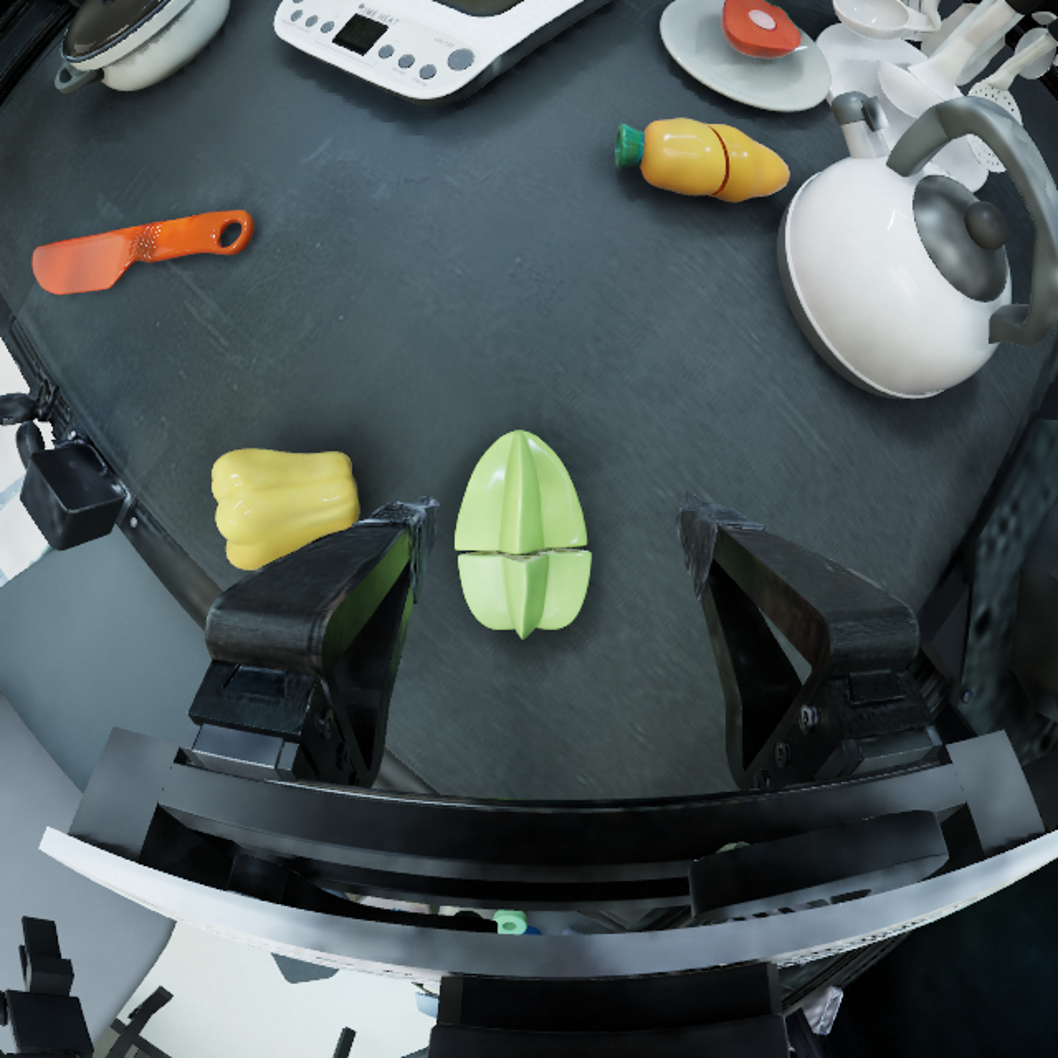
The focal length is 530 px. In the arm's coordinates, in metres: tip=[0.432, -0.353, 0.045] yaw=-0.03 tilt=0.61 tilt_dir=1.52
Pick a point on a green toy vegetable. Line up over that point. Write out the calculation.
Green toy vegetable: at (534, 490)
Where the gripper would land: (553, 495)
Error right in the picture ≈ -0.007 m
Error up in the picture ≈ 0.002 m
Picture right, in the arm's axes = (cos(yaw), sin(yaw)) = (cos(-0.03), sin(-0.03)) = (1.000, -0.030)
Picture up, in the arm's axes = (-sin(yaw), cos(yaw)) = (0.030, 1.000)
Move = error right * picture right + error up * picture up = -0.007 * (1.000, -0.030) + 0.002 * (0.030, 1.000) = (-0.007, 0.002) m
Target = tip + move = (0.432, -0.353) + (-0.007, 0.002) = (0.425, -0.351) m
Length of the move = sqrt((-0.007)^2 + 0.002^2) = 0.007 m
Lined up before the move (within 0.02 m)? 0.007 < 0.02, so yes
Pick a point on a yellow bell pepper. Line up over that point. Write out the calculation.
Yellow bell pepper: at (263, 514)
Where the gripper would land: (553, 495)
Error right in the picture ≈ -0.106 m
Error up in the picture ≈ -0.007 m
Picture right, in the arm's axes = (cos(yaw), sin(yaw)) = (cos(-0.03), sin(-0.03)) = (1.000, -0.030)
Picture up, in the arm's axes = (-sin(yaw), cos(yaw)) = (0.030, 1.000)
Move = error right * picture right + error up * picture up = -0.106 * (1.000, -0.030) + (-0.007) * (0.030, 1.000) = (-0.106, -0.004) m
Target = tip + move = (0.432, -0.353) + (-0.106, -0.004) = (0.326, -0.357) m
Length of the move = sqrt((-0.106)^2 + (-0.004)^2) = 0.106 m
Lined up before the move (within 0.02 m)? 0.106 >= 0.02, so no
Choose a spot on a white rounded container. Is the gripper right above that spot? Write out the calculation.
White rounded container: at (923, 343)
Where the gripper would land: (553, 495)
Error right in the picture ≈ 0.150 m
Error up in the picture ≈ 0.069 m
Picture right, in the arm's axes = (cos(yaw), sin(yaw)) = (cos(-0.03), sin(-0.03)) = (1.000, -0.030)
Picture up, in the arm's axes = (-sin(yaw), cos(yaw)) = (0.030, 1.000)
Move = error right * picture right + error up * picture up = 0.150 * (1.000, -0.030) + 0.069 * (0.030, 1.000) = (0.152, 0.065) m
Target = tip + move = (0.432, -0.353) + (0.152, 0.065) = (0.584, -0.288) m
Length of the move = sqrt(0.152^2 + 0.065^2) = 0.165 m
Lined up (within 0.02 m)? 0.165 >= 0.02, so no
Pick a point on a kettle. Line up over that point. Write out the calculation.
Kettle: at (981, 253)
Where the gripper would land: (553, 495)
Error right in the picture ≈ 0.167 m
Error up in the picture ≈ 0.104 m
Picture right, in the arm's axes = (cos(yaw), sin(yaw)) = (cos(-0.03), sin(-0.03)) = (1.000, -0.030)
Picture up, in the arm's axes = (-sin(yaw), cos(yaw)) = (0.030, 1.000)
Move = error right * picture right + error up * picture up = 0.167 * (1.000, -0.030) + 0.104 * (0.030, 1.000) = (0.170, 0.099) m
Target = tip + move = (0.432, -0.353) + (0.170, 0.099) = (0.602, -0.254) m
Length of the move = sqrt(0.170^2 + 0.099^2) = 0.197 m
Lined up before the move (within 0.02 m)? 0.197 >= 0.02, so no
